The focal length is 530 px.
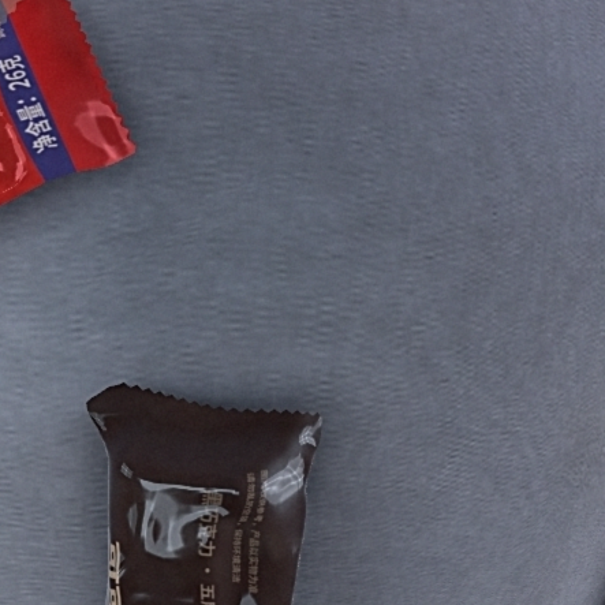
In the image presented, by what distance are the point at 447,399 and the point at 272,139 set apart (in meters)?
0.08

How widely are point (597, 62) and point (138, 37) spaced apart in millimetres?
131

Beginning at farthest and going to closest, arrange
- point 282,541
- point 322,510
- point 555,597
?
point 555,597 → point 322,510 → point 282,541

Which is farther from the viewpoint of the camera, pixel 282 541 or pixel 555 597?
pixel 555 597

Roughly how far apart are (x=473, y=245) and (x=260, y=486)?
79 millimetres

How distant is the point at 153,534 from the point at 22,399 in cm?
4.3

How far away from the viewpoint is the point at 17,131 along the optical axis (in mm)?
88

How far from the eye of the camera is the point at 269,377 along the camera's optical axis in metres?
0.12

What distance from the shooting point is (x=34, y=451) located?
0.11m

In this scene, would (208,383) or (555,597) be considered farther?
(555,597)

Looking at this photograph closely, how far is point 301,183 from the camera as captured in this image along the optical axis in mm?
115

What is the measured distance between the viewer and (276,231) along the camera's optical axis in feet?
0.38

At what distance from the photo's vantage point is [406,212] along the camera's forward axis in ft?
0.41

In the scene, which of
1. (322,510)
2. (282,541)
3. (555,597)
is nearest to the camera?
(282,541)

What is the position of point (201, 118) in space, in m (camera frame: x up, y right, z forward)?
(0.039, -0.020, 0.105)

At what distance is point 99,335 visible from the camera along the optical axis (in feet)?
0.35

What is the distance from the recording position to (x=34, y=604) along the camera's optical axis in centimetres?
11.6

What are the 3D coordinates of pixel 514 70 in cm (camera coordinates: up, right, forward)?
(6.1, 5.9, 12.6)

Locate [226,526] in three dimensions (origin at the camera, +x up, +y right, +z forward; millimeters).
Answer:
(-45, -14, 99)

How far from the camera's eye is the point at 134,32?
0.319 ft

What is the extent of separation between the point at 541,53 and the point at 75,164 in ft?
0.41

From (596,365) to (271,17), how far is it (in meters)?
0.14
